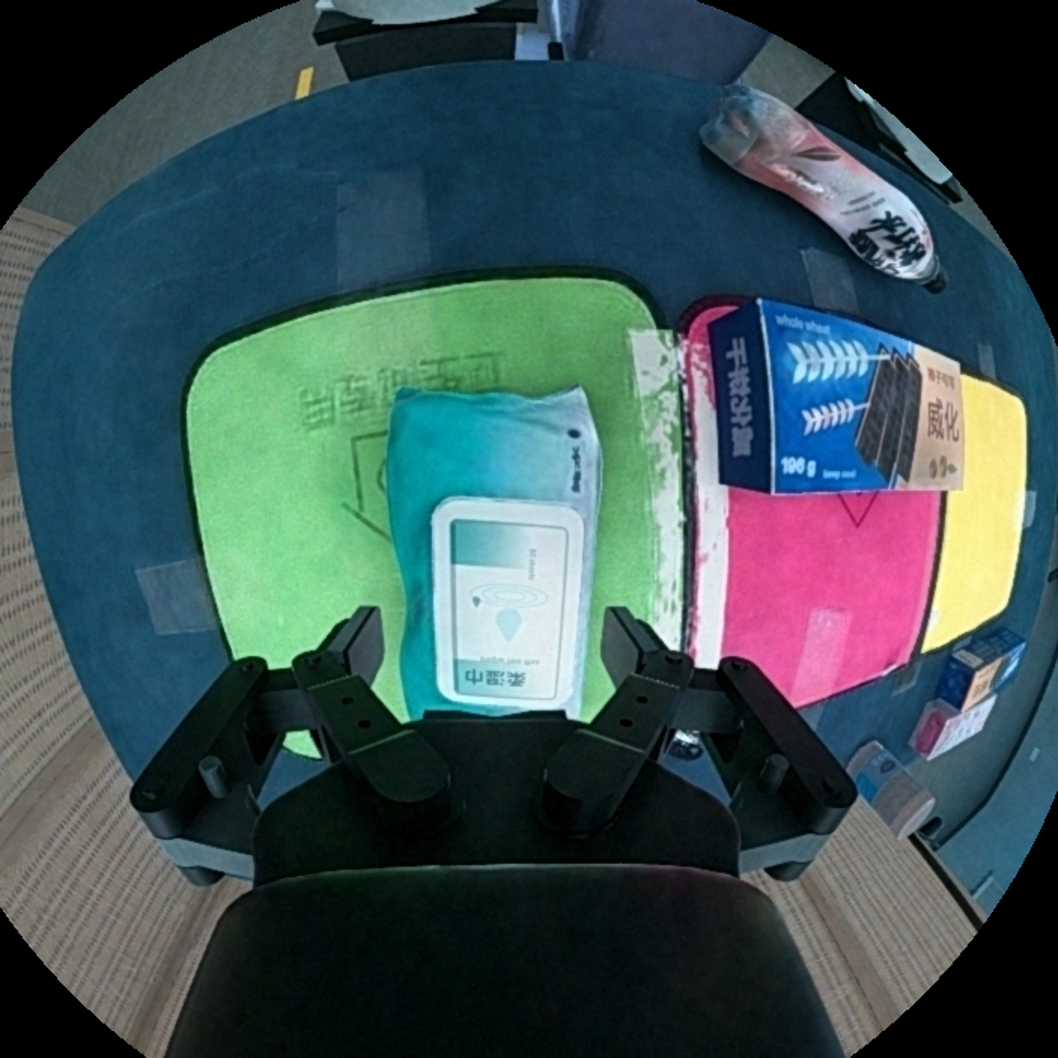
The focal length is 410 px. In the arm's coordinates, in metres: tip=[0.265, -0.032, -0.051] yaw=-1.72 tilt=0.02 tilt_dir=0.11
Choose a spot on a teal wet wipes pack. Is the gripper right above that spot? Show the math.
Teal wet wipes pack: at (533, 473)
Spot straight below the gripper: (492, 596)
Offset right in the image ≈ 0.016 m
Offset up in the image ≈ 0.054 m
Image right, in the arm's axes = (cos(yaw), sin(yaw)) = (cos(-1.72), sin(-1.72)) = (-0.149, -0.989)
Image up, in the arm's axes = (-sin(yaw), cos(yaw)) = (0.989, -0.149)
Move = offset right × image right + offset up × image up = 0.016 × (-0.149, -0.989) + 0.054 × (0.989, -0.149) = (0.051, -0.024) m
Target = tip + move = (0.265, -0.032) + (0.051, -0.024) = (0.316, -0.056) m
Length of the move = √(0.051² + (-0.024)²) = 0.056 m
Lined up (within 0.02 m)? 0.056 ≥ 0.02, so no
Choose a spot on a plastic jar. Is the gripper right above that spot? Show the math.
Plastic jar: at (884, 774)
Spot straight below the gripper: (492, 596)
Offset right in the image ≈ 0.380 m
Offset up in the image ≈ -0.192 m
Image right, in the arm's axes = (cos(yaw), sin(yaw)) = (cos(-1.72), sin(-1.72)) = (-0.149, -0.989)
Image up, in the arm's axes = (-sin(yaw), cos(yaw)) = (0.989, -0.149)
Move = offset right × image right + offset up × image up = 0.380 × (-0.149, -0.989) + (-0.192) × (0.989, -0.149) = (-0.247, -0.347) m
Target = tip + move = (0.265, -0.032) + (-0.247, -0.347) = (0.018, -0.379) m
Length of the move = √((-0.247)² + (-0.347)²) = 0.426 m
Lined up (within 0.02 m)? 0.426 ≥ 0.02, so no
